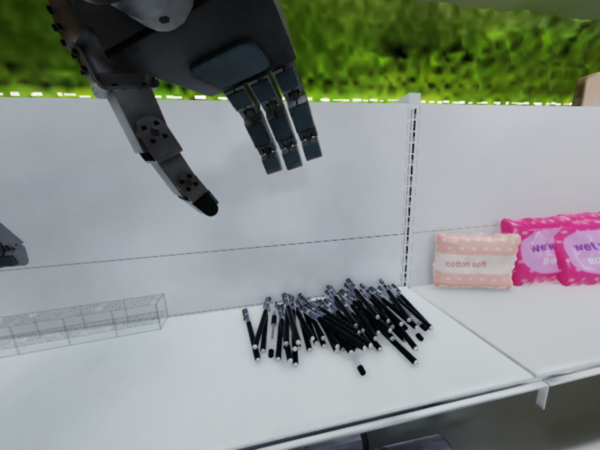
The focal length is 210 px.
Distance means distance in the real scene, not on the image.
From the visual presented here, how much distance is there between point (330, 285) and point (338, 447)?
27.0cm

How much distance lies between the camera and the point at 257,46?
0.527 feet

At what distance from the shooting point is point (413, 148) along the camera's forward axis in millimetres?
489

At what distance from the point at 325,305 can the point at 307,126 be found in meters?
0.341

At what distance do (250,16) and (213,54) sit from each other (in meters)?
0.039

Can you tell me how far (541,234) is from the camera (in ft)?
1.714

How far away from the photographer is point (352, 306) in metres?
0.438

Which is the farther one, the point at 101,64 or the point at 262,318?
the point at 262,318

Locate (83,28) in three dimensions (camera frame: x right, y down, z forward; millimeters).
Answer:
(-120, -109, 117)

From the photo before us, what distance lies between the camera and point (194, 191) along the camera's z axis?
0.195 m

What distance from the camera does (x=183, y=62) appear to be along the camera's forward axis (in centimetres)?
15.0

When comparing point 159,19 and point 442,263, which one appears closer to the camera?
point 159,19

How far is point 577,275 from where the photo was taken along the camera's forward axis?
49.9cm

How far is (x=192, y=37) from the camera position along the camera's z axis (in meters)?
0.127

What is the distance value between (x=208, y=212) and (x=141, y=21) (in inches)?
5.57

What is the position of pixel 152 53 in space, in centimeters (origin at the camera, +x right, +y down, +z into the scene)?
(-9.1, -10.6, 13.0)

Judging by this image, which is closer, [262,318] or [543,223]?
[262,318]
